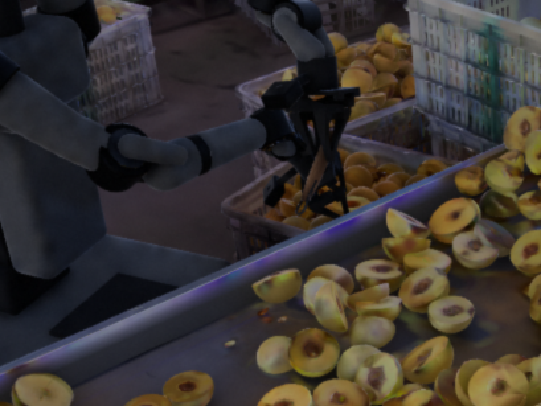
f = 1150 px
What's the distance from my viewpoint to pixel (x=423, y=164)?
approx. 215 centimeters
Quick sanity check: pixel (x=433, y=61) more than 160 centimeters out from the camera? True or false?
true
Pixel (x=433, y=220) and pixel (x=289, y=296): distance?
approx. 27 centimeters
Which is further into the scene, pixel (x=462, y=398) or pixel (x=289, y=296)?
pixel (x=289, y=296)
